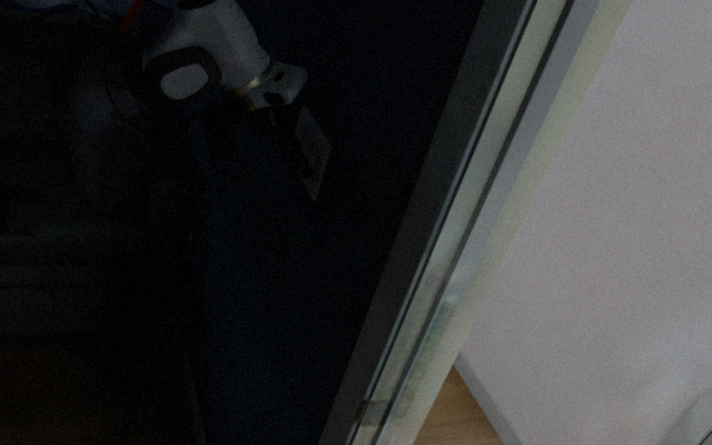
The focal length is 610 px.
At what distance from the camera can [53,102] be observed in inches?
88.54

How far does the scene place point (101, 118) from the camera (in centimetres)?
193.4

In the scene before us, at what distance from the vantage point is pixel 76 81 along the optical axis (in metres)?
2.18

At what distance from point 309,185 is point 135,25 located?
391 millimetres

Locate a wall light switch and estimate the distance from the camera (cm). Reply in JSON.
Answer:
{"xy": [314, 188], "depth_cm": 109.7}

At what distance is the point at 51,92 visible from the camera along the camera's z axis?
2244 millimetres

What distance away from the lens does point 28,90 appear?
2158mm

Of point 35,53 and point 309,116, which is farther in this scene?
point 35,53

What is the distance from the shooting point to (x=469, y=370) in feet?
7.98

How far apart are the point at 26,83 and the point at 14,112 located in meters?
0.11

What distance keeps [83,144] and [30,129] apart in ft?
1.15

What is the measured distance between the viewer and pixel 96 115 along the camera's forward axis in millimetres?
1974

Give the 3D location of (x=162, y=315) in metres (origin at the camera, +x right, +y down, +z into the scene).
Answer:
(-0.583, 0.279, 1.837)

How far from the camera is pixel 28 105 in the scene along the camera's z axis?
2.16 meters

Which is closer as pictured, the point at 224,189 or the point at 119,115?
the point at 224,189

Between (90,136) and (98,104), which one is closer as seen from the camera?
(90,136)

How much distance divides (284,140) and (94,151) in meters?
1.21

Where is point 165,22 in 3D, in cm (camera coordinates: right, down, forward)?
(-29.1, -30.5, 93.1)
